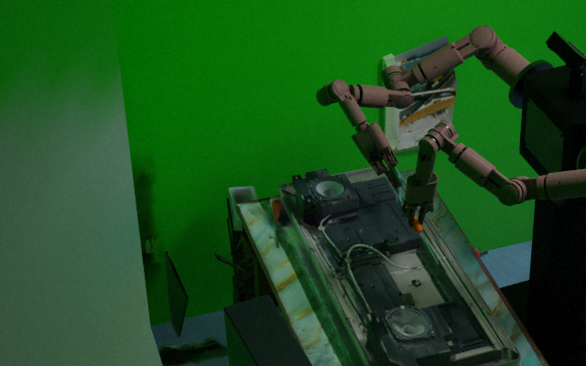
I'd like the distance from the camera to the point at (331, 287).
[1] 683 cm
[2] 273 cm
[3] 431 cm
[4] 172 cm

[3] 431 cm

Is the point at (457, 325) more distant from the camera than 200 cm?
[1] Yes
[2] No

[1] Yes

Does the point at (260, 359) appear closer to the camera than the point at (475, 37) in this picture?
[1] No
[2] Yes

[2] Yes

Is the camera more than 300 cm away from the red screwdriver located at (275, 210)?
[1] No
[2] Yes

[2] Yes

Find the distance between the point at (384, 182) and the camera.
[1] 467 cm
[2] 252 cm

[1] 467 cm

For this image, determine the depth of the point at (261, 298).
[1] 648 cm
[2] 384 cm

[2] 384 cm

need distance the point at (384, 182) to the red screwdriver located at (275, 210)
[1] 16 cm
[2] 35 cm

[2] 35 cm

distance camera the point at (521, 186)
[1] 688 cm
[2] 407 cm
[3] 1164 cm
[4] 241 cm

[2] 407 cm

